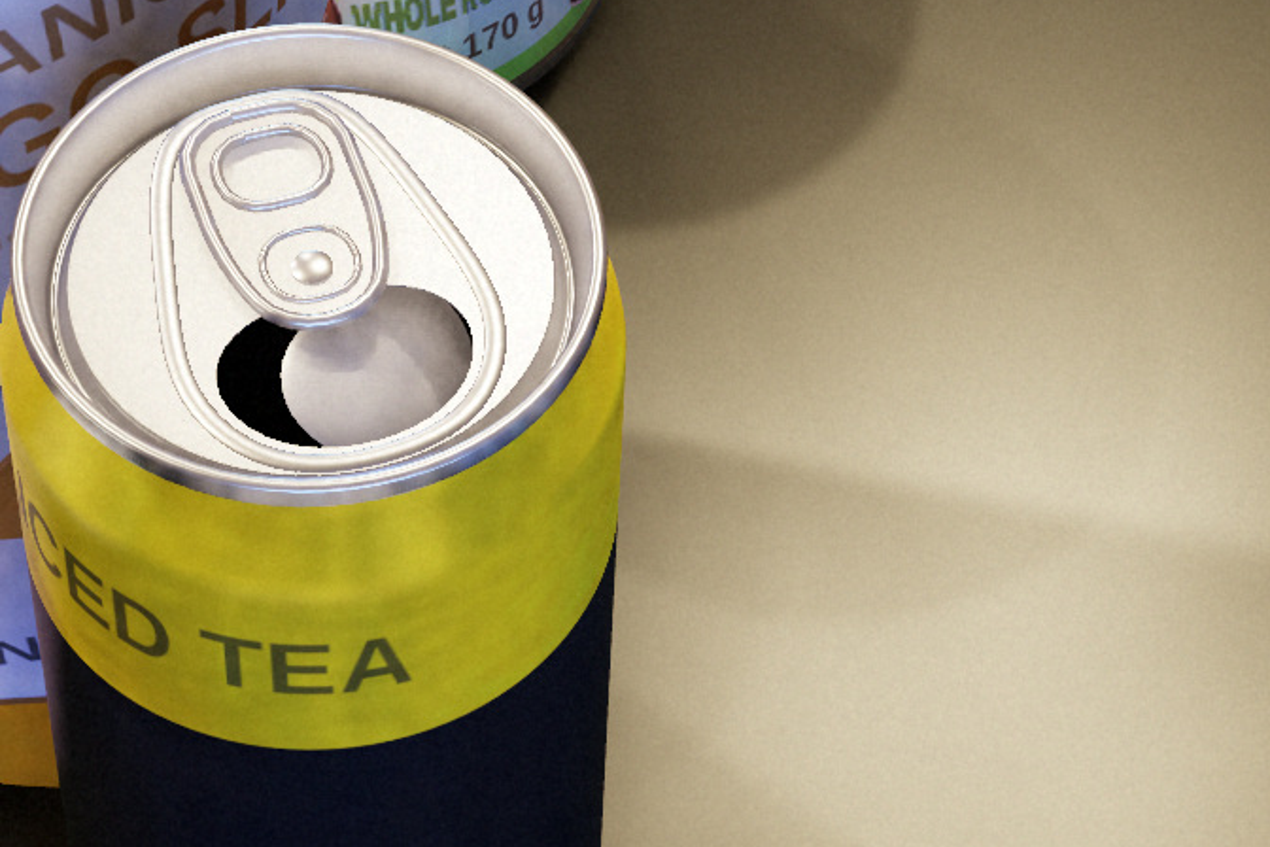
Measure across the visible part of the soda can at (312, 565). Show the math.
True size ~ 5.5 cm
Edge pixels: (26, 565), (615, 565)
Size in the image = 615 - 26 = 589 px
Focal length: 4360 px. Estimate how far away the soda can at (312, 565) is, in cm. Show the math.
Distance from the camera = focal length * true size / size in the image = 4360 * 5.5 / 589 = 40.7 cm
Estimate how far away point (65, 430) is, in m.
0.38
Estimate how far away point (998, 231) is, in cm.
58.3
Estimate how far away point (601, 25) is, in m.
0.60
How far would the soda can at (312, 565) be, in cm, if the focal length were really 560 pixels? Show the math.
Distance from the camera = focal length * true size / size in the image = 560 * 5.5 / 589 = 5.2 cm
